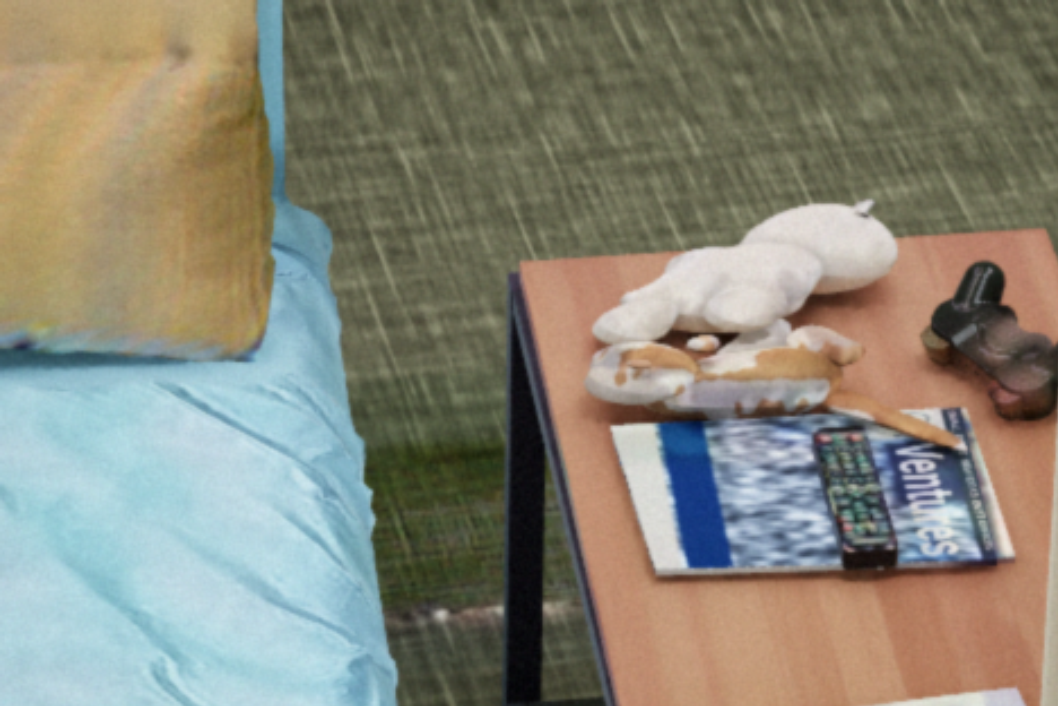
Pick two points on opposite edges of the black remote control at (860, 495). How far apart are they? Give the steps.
Actual size ≈ 4.7 cm
Opposite edges: (827, 504), (883, 490)
Size in the image = √((883 − 827)² + (504 − 490)²) = 58 px
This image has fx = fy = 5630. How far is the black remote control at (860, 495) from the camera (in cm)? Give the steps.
Depth = focal length × actual size / size in the image = 5630 × 4.7 / 58 = 456.2 cm
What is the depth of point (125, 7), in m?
4.540
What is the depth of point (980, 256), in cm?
465.3
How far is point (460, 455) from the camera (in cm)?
521.9
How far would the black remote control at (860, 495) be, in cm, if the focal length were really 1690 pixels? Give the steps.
Depth = focal length × actual size / size in the image = 1690 × 4.7 / 58 = 136.9 cm
